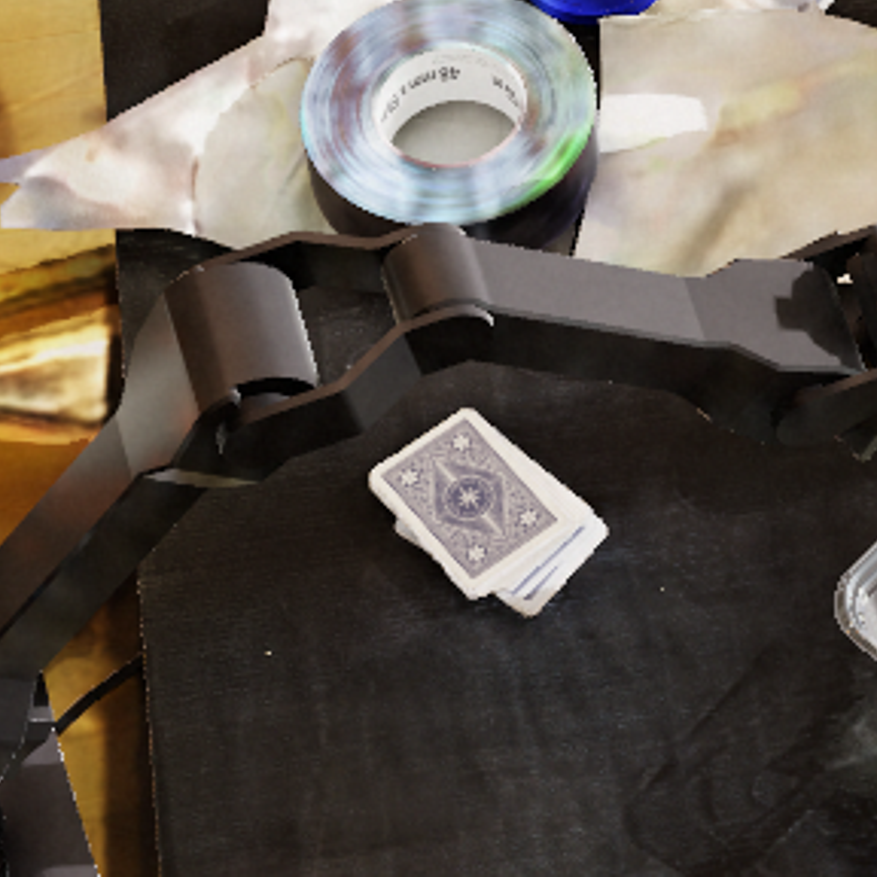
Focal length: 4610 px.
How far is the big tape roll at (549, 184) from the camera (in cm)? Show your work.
Real size: about 15.6 cm
Edge pixels: (301, 105), (599, 125)
Size in the image = sqrt((599 - 301)^2 + (125 - 105)^2) = 299 px
Depth = focal length * real size / size in the image = 4610 * 15.6 / 299 = 240.5 cm
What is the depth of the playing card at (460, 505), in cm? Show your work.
Real size: about 6.3 cm
Edge pixels: (423, 538), (514, 458)
Size in the image = sqrt((514 - 423)^2 + (538 - 458)^2) = 121 px
Depth = focal length * real size / size in the image = 4610 * 6.3 / 121 = 240.0 cm
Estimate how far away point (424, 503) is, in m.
2.303
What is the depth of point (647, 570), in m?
2.296
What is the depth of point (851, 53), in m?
2.464
